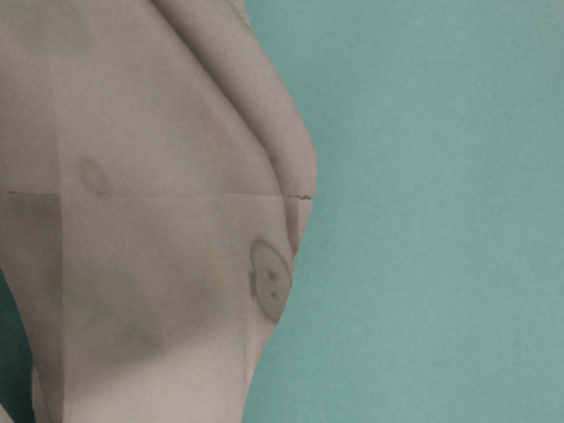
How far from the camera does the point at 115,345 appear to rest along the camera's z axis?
7.1 centimetres

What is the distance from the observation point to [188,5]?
81 millimetres

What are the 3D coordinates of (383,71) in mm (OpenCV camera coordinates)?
(23, -34, 152)

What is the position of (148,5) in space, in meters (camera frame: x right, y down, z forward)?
(-0.019, -0.029, 0.079)

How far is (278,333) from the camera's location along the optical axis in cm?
15.5

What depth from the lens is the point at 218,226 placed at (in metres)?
0.08

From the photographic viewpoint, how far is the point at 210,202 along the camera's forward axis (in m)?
0.08

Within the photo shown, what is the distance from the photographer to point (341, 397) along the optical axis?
0.539 feet

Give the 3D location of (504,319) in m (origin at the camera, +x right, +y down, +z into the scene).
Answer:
(0.060, 0.032, 0.177)

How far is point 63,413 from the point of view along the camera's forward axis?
7.0 cm

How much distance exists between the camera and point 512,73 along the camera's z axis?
0.16m

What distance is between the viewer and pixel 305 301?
0.16 meters
